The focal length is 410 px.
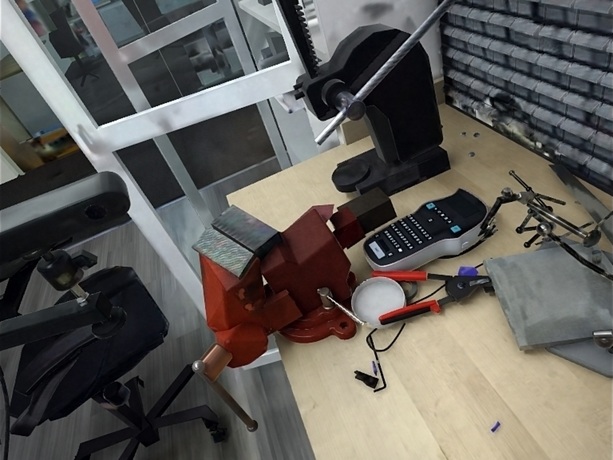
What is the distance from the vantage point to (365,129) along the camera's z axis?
3.308 feet

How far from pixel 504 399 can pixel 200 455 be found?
1.361m

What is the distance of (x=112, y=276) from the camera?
5.292ft

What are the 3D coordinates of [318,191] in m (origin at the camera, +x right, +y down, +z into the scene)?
(0.026, -0.086, 0.905)

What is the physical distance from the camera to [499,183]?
0.758m

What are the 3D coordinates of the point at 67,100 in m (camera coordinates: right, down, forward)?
(-0.527, -0.286, 0.904)

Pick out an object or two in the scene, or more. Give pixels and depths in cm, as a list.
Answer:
- red bench vise [231, 298]: 53.9 cm
- crimping pliers [461, 289]: 58.5 cm
- black label maker [438, 230]: 64.8 cm

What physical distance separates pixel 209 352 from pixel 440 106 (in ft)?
2.700

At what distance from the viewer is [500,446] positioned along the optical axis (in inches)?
17.52

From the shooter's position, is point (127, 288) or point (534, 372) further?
point (127, 288)

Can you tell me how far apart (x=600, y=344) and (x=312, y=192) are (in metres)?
0.586

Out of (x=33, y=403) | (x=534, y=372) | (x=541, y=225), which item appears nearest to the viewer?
(x=541, y=225)

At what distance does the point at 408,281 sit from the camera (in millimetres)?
642

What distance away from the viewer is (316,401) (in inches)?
21.40

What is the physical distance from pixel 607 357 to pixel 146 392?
177.6 centimetres

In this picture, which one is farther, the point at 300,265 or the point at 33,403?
the point at 33,403

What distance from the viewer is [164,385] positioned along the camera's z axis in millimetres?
1793

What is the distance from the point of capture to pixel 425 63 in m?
0.698
